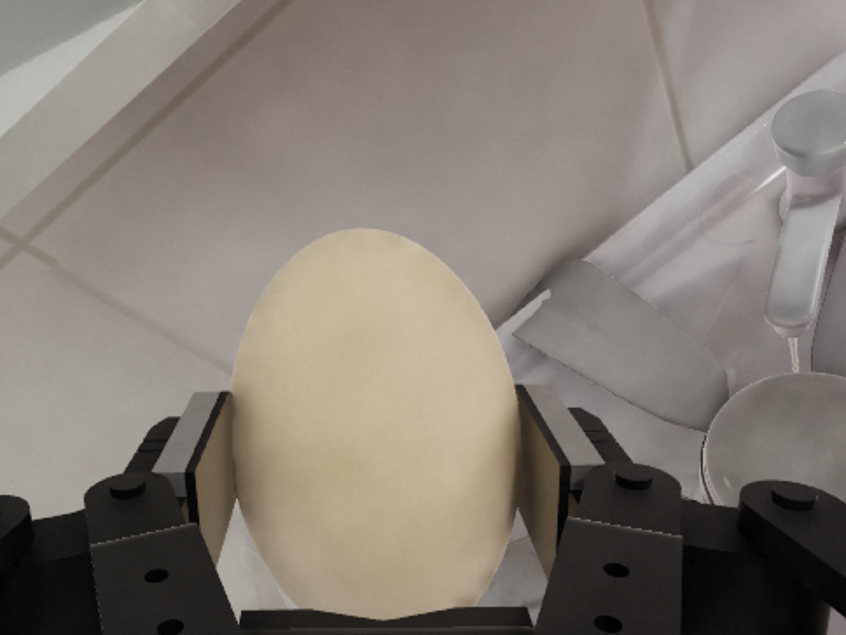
Prompt: Should the TCP slide left or right to align with the white tap knob? Reply in plain English.
Response: Right!

Prompt: How far does the TCP still need to travel forward to reach the level of the white tap knob? Reply in plain English.
Response: Looks like 27.8 centimetres.

Prompt: I'm the arm. In my wrist camera, how far is the white tap knob above or below where I'm pointing? Reply in plain English.
Response: Roughly 4.3 centimetres up.

